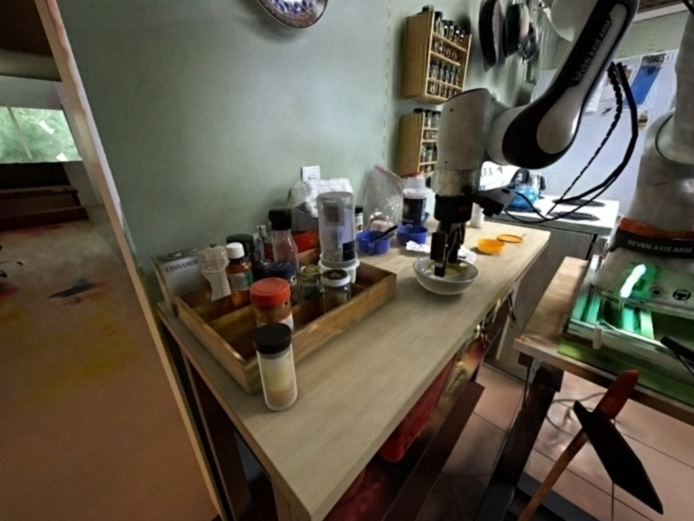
closest to lens, pixel (394,512) or pixel (243,48) - pixel (243,48)
estimated depth of the upturned jar at (341,240) - 0.561 m
front-most of pixel (111,489), pixel (614,191) - pixel (111,489)
d(the upturned jar at (341,240), pixel (556,290)) - 0.598 m
pixel (592,104) range from camera - 1.674 m
